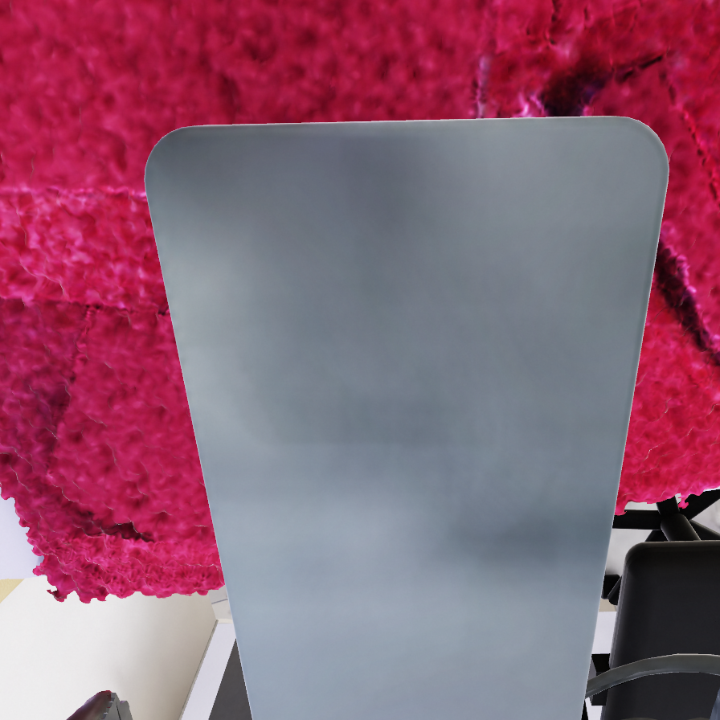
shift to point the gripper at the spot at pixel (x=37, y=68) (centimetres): left: 8.5 / up: 9.4
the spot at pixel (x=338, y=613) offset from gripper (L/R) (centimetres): left: 1.6
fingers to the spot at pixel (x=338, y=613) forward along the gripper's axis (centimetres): 2.2
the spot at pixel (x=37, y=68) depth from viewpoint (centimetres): 13.0
